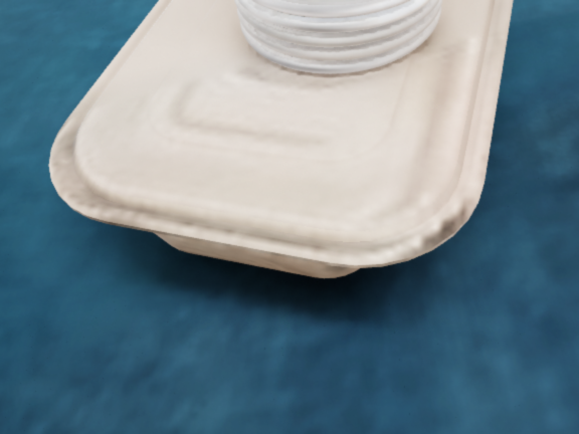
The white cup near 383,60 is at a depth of 0.153 m.
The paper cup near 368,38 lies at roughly 0.146 m from the camera.
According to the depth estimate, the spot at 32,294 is 0.185 m from the camera.
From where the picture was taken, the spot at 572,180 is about 0.182 m away.
